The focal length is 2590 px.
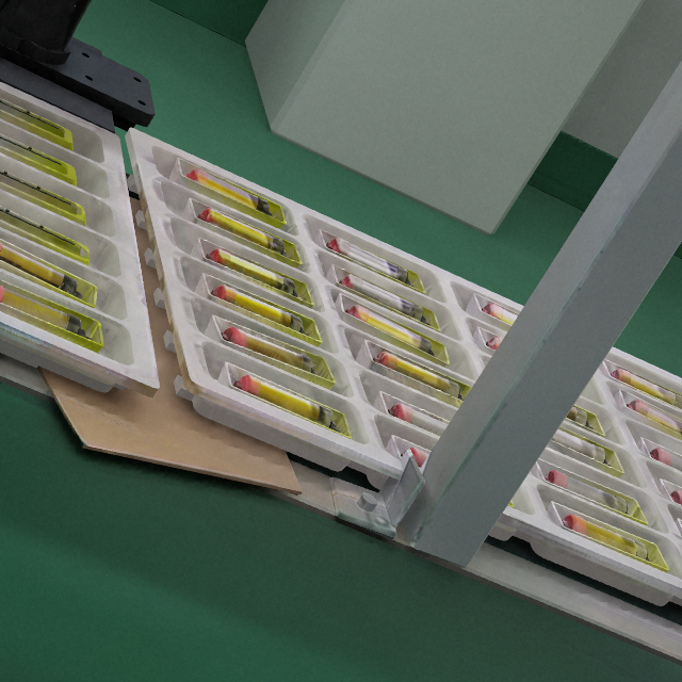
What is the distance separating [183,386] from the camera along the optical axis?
140.0cm

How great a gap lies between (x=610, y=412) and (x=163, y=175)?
324 millimetres

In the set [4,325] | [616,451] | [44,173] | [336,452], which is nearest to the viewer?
[4,325]

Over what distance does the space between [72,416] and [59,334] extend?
0.172 feet

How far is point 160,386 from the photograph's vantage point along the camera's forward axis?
1.398 metres

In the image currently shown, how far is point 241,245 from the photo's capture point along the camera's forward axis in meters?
1.566

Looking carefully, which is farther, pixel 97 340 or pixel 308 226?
pixel 308 226

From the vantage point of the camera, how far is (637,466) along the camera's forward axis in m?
1.613

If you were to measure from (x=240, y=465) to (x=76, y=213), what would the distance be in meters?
0.215

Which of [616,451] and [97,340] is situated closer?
[97,340]

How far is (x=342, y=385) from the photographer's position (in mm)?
1481

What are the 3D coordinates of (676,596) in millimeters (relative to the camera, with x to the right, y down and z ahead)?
(192, 146, 1487)

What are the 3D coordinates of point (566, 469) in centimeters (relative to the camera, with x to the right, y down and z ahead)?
(13.6, 7.7, 156.1)

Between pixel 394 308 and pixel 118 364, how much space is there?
1.055 ft

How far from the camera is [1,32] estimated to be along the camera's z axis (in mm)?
1697

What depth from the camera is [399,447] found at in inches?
57.20

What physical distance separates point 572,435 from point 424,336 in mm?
110

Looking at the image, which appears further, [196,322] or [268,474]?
[196,322]

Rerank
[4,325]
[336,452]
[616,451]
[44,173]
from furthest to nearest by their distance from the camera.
[616,451], [44,173], [336,452], [4,325]

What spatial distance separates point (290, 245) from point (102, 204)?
5.95 inches

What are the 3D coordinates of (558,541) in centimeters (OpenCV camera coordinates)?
(12.2, 11.3, 145.4)

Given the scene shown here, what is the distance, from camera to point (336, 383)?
1.489 m

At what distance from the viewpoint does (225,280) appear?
4.971 ft
